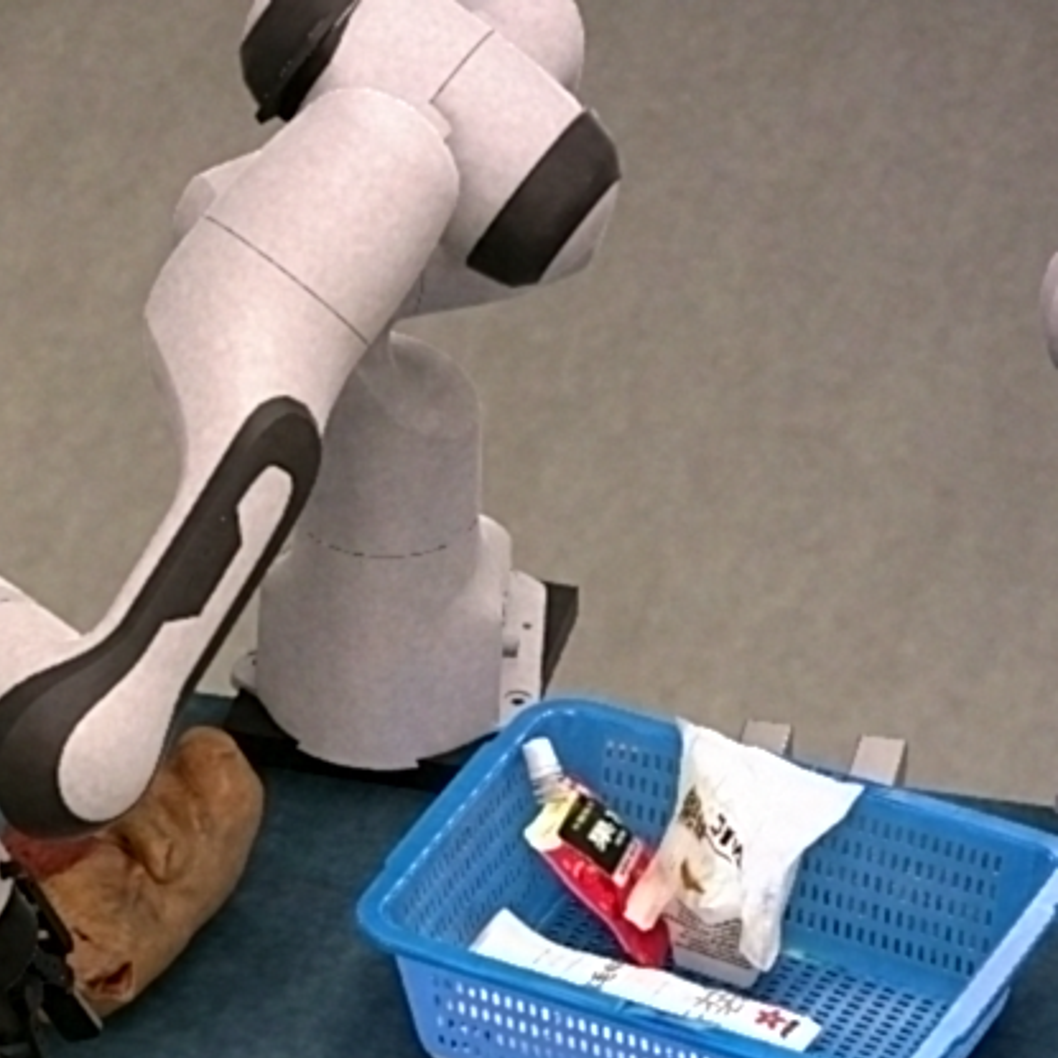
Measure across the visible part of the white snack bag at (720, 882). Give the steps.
True size: about 13.5 cm
Edge pixels: (689, 968), (769, 753)
Size in the image = sqrt((769 - 689)^2 + (968 - 753)^2) = 229 px
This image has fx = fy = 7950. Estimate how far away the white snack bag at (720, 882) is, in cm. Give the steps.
Depth = focal length * true size / size in the image = 7950 * 13.5 / 229 = 468.7 cm
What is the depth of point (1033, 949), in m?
4.402
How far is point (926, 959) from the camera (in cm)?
453.6
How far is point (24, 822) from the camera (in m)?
4.068
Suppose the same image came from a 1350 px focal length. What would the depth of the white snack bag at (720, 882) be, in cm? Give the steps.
Depth = focal length * true size / size in the image = 1350 * 13.5 / 229 = 79.6 cm
